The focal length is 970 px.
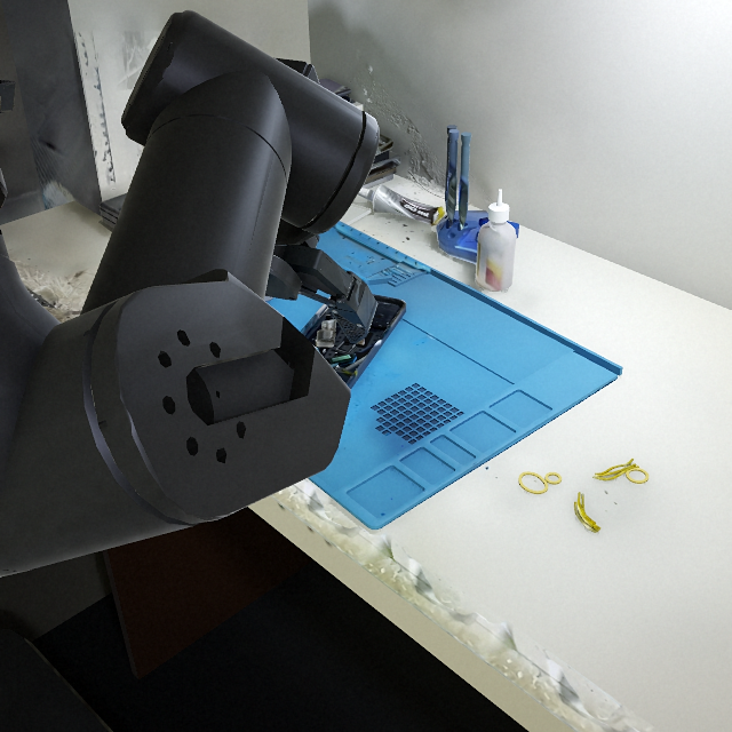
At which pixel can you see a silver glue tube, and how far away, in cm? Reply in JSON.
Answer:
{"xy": [426, 214], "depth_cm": 111.7}

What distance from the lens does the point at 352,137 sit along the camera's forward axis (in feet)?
1.689

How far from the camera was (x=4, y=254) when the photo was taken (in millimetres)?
304

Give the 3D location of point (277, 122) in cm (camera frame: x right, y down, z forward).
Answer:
(-4.5, -12.3, 48.7)

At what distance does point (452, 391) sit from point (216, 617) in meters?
0.875

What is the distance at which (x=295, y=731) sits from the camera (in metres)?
1.408

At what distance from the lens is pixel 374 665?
59.12 inches

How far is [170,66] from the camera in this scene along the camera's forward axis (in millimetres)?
476

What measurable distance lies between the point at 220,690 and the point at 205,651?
8.0cm

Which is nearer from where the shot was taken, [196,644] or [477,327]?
[477,327]

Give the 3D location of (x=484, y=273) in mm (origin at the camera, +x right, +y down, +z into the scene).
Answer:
(119, -92, 968)

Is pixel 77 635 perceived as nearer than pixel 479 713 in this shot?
No

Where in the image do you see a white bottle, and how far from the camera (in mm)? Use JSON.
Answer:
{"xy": [492, 270], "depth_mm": 962}

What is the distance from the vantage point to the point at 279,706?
4.737ft

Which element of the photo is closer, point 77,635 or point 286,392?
point 286,392

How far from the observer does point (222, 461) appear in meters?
0.306

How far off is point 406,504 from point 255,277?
1.097ft

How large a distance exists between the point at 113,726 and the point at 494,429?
3.022 feet

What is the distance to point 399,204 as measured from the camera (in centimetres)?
111.2
